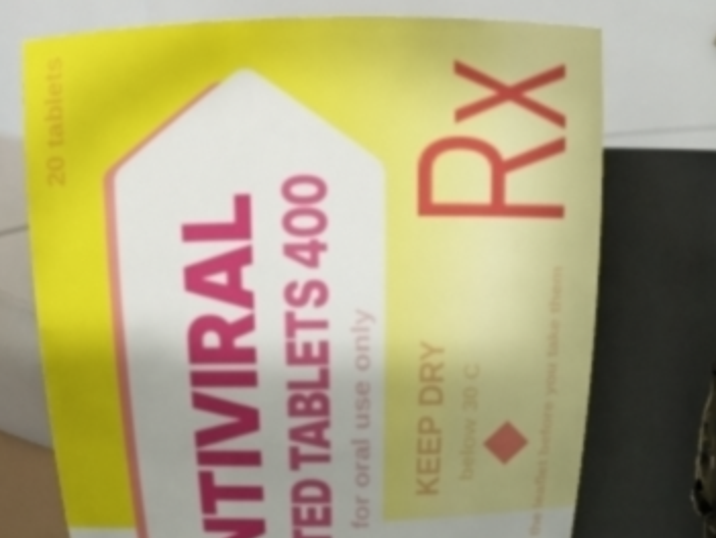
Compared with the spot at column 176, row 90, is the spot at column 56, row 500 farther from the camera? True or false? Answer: true
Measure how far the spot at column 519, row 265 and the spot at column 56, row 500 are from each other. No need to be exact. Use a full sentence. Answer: The real-world distance between the spot at column 519, row 265 and the spot at column 56, row 500 is approximately 51cm.
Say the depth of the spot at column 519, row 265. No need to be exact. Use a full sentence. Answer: In this image, the depth of the spot at column 519, row 265 is roughly 8cm.
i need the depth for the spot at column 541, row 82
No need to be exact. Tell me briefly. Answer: The depth of the spot at column 541, row 82 is 8cm.
